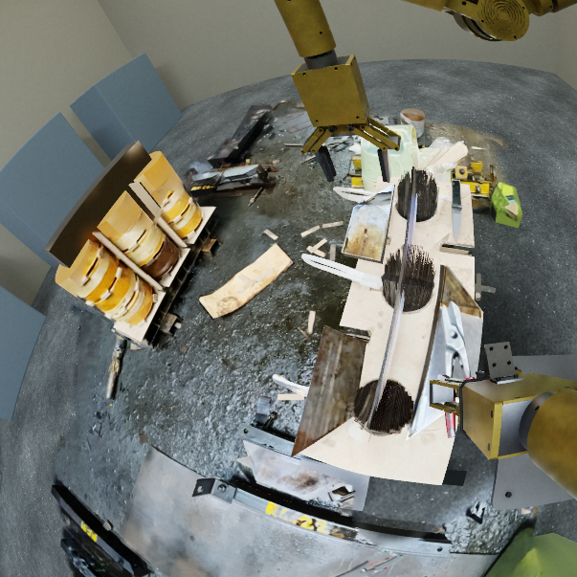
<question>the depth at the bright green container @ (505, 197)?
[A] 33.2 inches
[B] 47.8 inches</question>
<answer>[A]</answer>
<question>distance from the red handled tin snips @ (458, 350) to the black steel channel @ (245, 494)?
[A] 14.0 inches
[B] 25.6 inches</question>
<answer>[B]</answer>
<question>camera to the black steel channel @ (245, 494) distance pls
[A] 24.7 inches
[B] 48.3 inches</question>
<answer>[A]</answer>
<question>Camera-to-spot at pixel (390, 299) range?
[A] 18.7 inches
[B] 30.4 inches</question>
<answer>[A]</answer>
